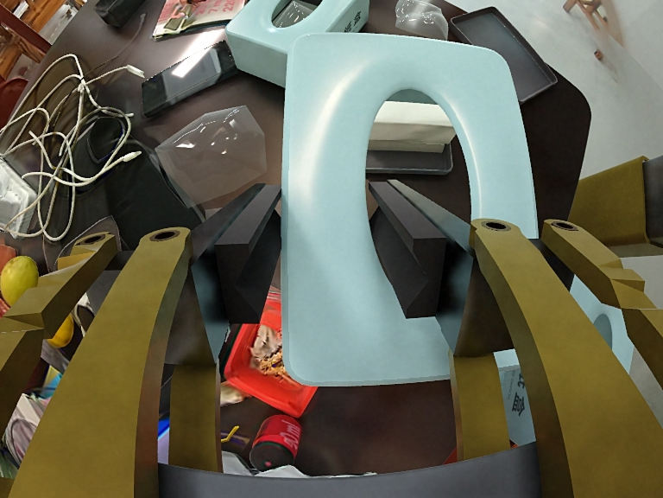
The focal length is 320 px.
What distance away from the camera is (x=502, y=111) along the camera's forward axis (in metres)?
0.120

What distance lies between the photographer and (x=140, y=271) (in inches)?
1.54

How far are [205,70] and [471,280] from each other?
40.5cm

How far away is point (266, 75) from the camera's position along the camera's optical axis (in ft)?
1.080

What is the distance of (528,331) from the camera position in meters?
0.026

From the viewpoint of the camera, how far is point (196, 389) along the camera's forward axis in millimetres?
53

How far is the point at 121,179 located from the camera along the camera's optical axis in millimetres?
340

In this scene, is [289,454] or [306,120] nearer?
[306,120]

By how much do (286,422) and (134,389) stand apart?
34.1cm

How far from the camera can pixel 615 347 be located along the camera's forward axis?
18.7cm

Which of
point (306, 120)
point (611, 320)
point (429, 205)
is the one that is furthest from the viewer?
point (611, 320)

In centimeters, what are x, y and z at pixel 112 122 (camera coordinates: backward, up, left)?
(-32.8, 16.7, 28.9)

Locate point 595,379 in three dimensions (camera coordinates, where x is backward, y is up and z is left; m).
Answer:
(-0.018, -0.011, -0.021)

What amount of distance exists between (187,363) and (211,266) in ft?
0.069

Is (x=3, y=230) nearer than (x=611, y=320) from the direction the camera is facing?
No

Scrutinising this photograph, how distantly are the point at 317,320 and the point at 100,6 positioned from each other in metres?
0.589

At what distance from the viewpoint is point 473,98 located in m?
0.120
